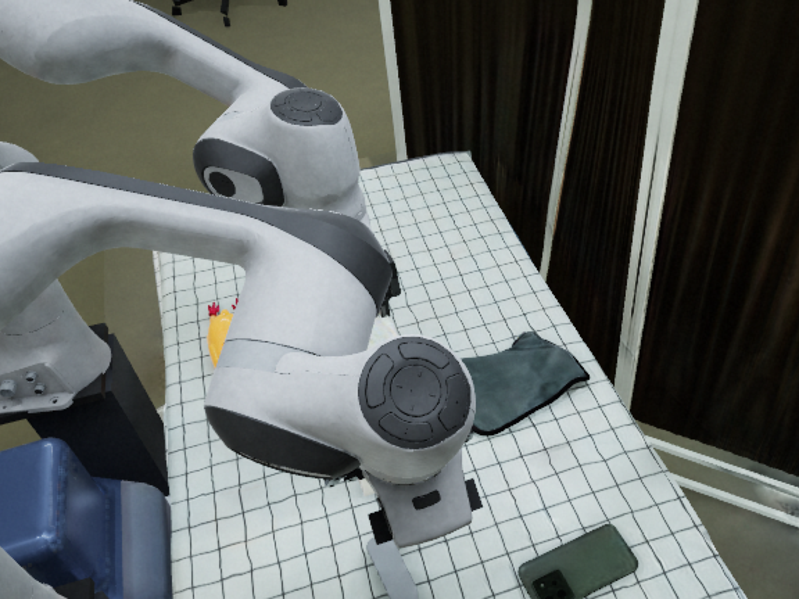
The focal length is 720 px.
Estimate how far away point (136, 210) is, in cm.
46.1
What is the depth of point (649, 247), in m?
1.37
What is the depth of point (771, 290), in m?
1.32
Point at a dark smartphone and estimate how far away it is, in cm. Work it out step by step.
Pixel: (593, 552)
Endpoints: (527, 593), (626, 543)
Size in pixels = √((626 − 527)² + (593 − 543)²) = 111 px
True size ≈ 15.2 cm
Distance from the camera = focal length × true size ÷ size in pixels = 720 × 15.2 ÷ 111 = 98.6 cm
